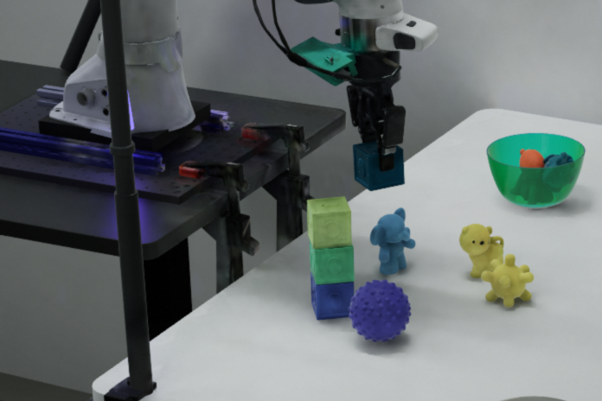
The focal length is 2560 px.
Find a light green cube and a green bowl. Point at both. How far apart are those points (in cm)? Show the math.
Light green cube: at (334, 230), depth ≈ 352.6 cm
Green bowl: at (556, 185), depth ≈ 387.6 cm
Gap in the image plane ≈ 34.5 cm
Depth gap = 387.6 - 352.6 = 35.0 cm
Distance = √(gap in the image plane² + depth gap²) = √(34.5² + 35.0²) = 49.1 cm
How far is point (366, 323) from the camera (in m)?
3.459
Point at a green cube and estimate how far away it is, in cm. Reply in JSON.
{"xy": [336, 264], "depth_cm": 354.3}
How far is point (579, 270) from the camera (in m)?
3.702
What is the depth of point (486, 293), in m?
3.639
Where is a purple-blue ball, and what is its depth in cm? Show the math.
Position in the image: (386, 309)
Edge pixels: (349, 311), (409, 311)
Apparent size = 409 - 349 = 60 px
Actual size ≈ 8.2 cm
Distance = focal length × actual size / apparent size = 2560 × 8.2 / 60 = 349.9 cm
